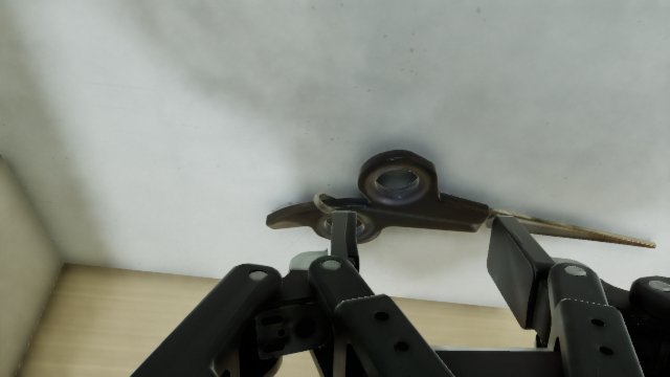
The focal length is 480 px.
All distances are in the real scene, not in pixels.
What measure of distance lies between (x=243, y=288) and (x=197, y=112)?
7.5cm

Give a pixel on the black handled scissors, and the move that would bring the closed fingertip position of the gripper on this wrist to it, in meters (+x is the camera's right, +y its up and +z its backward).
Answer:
(379, 203), offset (-0.014, 0.011, -0.015)

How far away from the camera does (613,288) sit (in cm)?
12.6

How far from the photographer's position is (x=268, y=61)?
0.144 meters

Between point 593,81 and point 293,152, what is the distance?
101 mm

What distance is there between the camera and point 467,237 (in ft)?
0.717

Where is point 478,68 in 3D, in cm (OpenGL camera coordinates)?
(4.4, 3.6, -14.4)

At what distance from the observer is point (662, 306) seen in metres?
0.111

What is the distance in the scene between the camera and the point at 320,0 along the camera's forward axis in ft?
0.419

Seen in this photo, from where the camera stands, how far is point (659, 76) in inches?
5.68

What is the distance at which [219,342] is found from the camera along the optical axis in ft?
0.303

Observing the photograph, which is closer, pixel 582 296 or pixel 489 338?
pixel 582 296

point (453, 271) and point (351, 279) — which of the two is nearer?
point (351, 279)

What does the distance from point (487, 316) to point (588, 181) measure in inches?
4.61

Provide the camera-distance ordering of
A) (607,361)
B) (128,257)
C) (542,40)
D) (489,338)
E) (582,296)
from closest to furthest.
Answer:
(607,361), (582,296), (542,40), (128,257), (489,338)

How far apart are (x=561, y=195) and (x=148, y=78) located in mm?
161

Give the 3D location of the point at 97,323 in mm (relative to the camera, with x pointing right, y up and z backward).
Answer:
(-117, -66, -235)

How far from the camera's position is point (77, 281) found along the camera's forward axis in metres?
0.245
